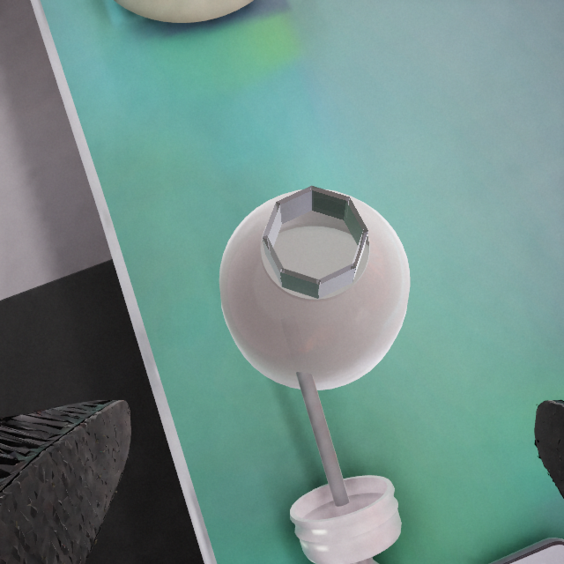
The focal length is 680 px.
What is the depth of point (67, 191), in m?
1.10
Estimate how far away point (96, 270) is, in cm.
74.6
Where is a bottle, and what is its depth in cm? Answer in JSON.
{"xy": [324, 303], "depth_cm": 19.7}
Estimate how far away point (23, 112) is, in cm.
114.4
